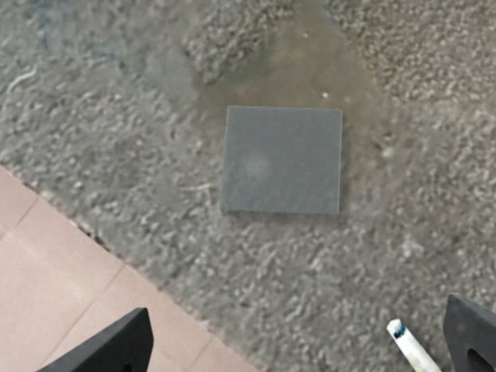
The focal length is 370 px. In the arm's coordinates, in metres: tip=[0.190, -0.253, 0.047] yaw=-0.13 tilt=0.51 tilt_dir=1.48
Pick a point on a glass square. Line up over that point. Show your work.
Glass square: pixel (292, 143)
Where the gripper would land: (299, 270)
Gap right in the image ≈ -0.002 m
Gap up in the image ≈ 0.072 m
Image right, in the arm's axes = (cos(yaw), sin(yaw)) = (cos(-0.13), sin(-0.13)) = (0.992, -0.130)
Image up, in the arm's axes = (-sin(yaw), cos(yaw)) = (0.130, 0.992)
Move = gap right × image right + gap up × image up = -0.002 × (0.992, -0.130) + 0.072 × (0.130, 0.992) = (0.007, 0.072) m
Goal = tip + move = (0.190, -0.253) + (0.007, 0.072) = (0.197, -0.181) m
Length of the move = √(0.007² + 0.072²) = 0.072 m
Already lined up (within 0.02 m)? 0.072 ≥ 0.02, so no
